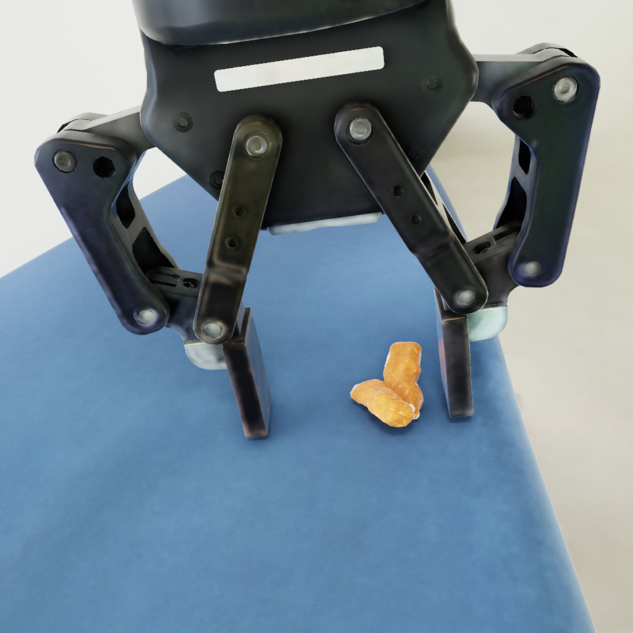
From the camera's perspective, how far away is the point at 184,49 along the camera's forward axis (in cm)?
16.7

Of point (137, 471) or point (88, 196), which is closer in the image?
point (88, 196)

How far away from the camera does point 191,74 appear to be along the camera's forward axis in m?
0.17

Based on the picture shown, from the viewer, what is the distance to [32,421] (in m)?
0.26

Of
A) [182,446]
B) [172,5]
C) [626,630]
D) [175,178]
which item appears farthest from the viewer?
[626,630]

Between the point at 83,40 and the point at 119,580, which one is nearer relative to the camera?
the point at 119,580

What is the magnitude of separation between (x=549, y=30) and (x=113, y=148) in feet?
1.46

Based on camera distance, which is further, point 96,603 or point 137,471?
point 137,471

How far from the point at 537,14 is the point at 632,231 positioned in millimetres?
191

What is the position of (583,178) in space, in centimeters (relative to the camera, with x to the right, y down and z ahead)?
(21.4, -11.0, 57.4)

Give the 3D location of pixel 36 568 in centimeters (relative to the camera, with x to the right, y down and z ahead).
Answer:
(-7.7, 6.9, 19.7)

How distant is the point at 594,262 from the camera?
0.61m

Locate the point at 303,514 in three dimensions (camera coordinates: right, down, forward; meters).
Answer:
(-0.004, 0.056, 0.201)

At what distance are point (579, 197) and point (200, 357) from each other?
0.46m

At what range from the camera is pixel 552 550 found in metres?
0.18

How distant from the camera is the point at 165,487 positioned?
0.715 ft

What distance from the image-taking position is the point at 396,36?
165 millimetres

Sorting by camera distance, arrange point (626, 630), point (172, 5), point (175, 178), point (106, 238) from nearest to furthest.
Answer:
point (172, 5) → point (106, 238) → point (175, 178) → point (626, 630)

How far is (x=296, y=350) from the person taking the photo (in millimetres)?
275

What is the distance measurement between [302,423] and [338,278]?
10.2cm

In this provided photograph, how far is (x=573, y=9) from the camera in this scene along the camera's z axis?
1.689ft

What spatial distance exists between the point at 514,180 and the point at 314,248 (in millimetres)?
161

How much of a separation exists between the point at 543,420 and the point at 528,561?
549mm
